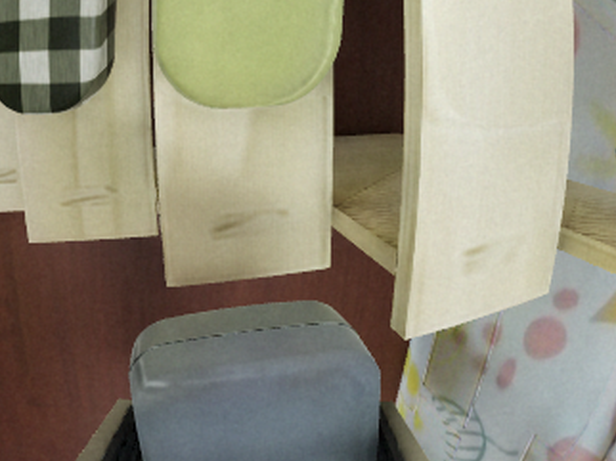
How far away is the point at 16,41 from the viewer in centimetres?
14.6

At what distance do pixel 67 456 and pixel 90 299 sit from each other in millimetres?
186

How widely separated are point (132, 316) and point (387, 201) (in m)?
0.252

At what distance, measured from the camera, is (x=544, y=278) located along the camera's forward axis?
16.2cm

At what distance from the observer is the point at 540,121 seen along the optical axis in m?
0.138

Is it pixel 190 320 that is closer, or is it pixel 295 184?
pixel 190 320

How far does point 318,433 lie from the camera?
10.4 cm

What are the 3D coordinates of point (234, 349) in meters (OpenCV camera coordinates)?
(-0.016, 0.027, 0.102)

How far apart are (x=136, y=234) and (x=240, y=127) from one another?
9.4 centimetres

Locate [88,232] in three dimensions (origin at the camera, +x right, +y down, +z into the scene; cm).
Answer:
(-10.8, 0.4, 21.5)

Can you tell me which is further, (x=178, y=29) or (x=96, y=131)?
(x=96, y=131)

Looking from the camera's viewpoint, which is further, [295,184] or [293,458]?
[295,184]

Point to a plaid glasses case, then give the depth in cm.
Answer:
(22,62), 15.0 cm

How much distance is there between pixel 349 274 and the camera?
41.3 cm

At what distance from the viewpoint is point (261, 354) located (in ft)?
0.329

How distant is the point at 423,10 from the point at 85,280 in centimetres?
31.7

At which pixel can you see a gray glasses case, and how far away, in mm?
[215,387], 95 mm

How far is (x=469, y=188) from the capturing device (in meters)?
0.134

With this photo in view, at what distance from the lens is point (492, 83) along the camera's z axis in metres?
0.126
